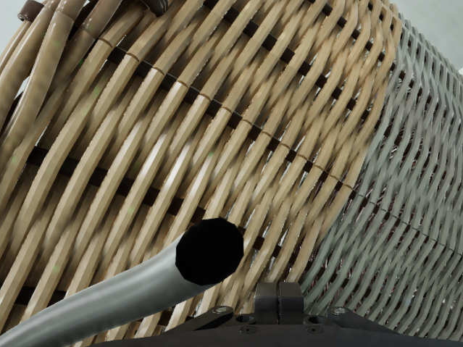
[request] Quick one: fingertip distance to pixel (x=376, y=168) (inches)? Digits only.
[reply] 3.1
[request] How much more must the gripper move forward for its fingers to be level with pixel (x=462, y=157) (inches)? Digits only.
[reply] 2.6
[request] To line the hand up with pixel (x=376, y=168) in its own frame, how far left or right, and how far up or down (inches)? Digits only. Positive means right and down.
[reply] 1.9, -2.1
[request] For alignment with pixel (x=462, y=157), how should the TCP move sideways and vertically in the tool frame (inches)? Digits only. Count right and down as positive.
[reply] 4.3, -2.4
